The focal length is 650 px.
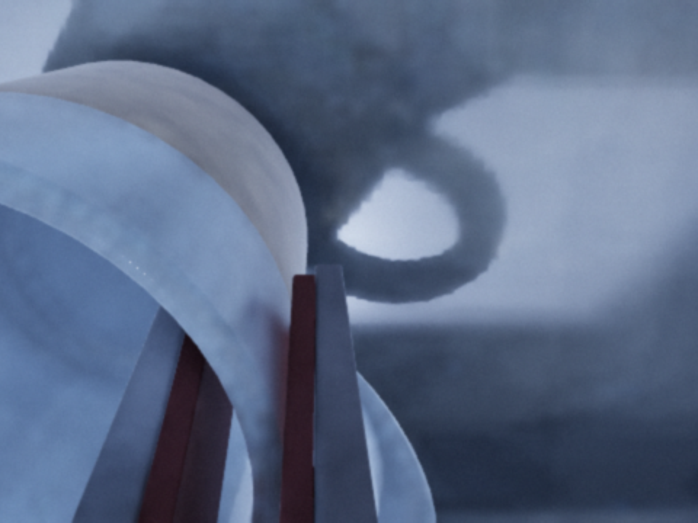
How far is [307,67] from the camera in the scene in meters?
0.152

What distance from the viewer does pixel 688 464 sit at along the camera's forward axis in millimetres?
191

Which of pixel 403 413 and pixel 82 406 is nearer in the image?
pixel 82 406

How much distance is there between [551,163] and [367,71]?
50mm

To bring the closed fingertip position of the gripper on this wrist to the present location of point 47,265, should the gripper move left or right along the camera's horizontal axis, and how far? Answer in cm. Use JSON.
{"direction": "left", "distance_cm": 5.8}

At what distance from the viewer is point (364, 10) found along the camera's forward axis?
5.82 inches

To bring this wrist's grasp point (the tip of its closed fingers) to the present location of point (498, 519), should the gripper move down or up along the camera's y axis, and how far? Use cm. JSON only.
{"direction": "down", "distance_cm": 6.5}

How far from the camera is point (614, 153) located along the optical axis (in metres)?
0.160

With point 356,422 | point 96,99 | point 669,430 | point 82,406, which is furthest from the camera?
point 669,430

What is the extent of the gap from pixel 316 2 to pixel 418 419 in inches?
4.42

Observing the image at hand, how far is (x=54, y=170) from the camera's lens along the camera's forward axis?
0.202ft

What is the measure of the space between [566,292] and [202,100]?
10.6cm

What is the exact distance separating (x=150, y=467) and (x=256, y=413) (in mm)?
12

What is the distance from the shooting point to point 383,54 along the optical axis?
0.496 feet

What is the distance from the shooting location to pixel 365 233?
0.166m

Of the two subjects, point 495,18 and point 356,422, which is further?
point 495,18

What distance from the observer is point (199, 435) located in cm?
7.0

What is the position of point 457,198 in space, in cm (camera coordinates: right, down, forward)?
(2.7, -1.6, 16.4)

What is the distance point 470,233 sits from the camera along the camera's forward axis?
0.547 ft

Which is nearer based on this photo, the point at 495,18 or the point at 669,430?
the point at 495,18

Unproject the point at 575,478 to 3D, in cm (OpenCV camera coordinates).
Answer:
(6.5, 6.3, 19.1)

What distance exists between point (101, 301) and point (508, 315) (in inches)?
4.09

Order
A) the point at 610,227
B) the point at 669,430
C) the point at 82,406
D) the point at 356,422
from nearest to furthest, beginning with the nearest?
1. the point at 356,422
2. the point at 82,406
3. the point at 610,227
4. the point at 669,430

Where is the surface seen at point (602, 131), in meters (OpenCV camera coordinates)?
(0.060, -0.031, 0.158)

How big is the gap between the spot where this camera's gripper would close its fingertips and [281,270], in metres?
0.010

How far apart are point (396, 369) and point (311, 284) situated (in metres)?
0.099

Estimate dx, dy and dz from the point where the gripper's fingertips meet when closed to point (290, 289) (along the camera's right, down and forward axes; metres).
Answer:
(0.004, -0.007, 0.005)
